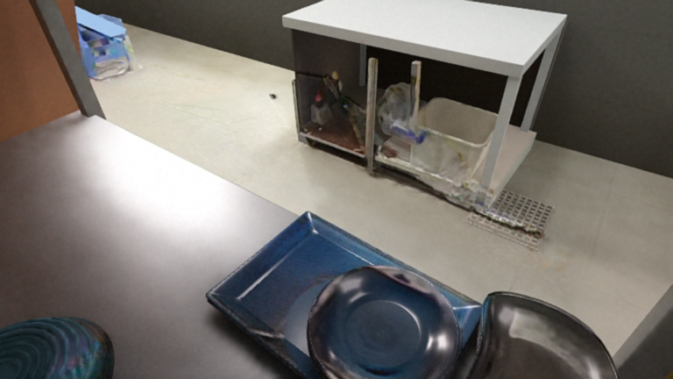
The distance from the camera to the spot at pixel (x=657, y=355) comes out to 379 millimetres.
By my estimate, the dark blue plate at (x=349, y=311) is 453 millimetres from the camera.
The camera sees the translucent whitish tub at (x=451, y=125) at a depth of 1792 millimetres.
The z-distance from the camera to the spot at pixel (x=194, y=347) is 474 millimetres.
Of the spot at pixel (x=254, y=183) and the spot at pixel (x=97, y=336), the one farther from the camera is the spot at pixel (x=254, y=183).
